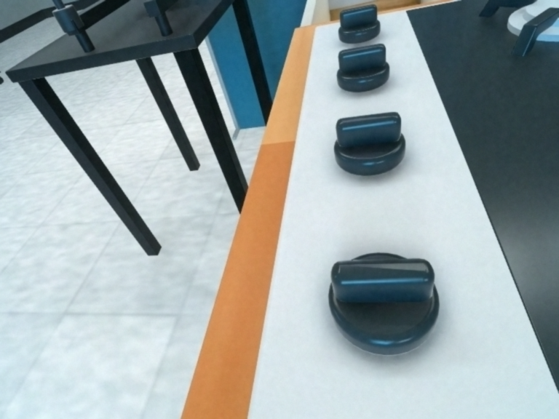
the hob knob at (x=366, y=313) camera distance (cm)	9.5
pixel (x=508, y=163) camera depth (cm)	13.6
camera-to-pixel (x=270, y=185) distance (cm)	17.1
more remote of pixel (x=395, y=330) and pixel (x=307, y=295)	pixel (x=307, y=295)
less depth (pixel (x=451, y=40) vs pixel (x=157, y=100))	pixel (x=451, y=40)
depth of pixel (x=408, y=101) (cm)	18.5
